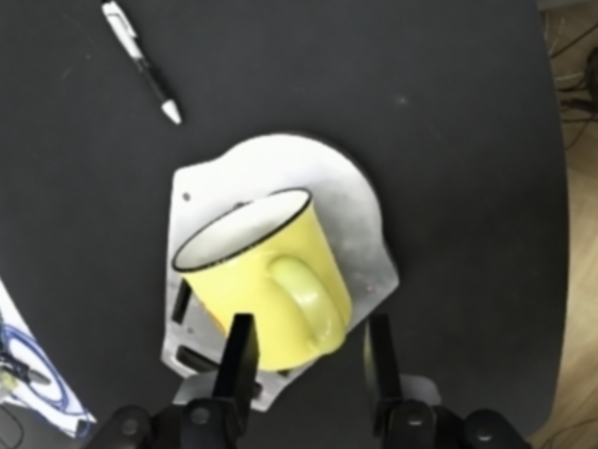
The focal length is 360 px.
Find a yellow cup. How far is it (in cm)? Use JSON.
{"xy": [296, 320], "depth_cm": 19.2}
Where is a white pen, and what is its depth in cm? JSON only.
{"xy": [108, 8], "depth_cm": 21.4}
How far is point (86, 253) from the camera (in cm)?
32.2
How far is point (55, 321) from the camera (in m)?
0.379
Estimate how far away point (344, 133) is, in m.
0.248
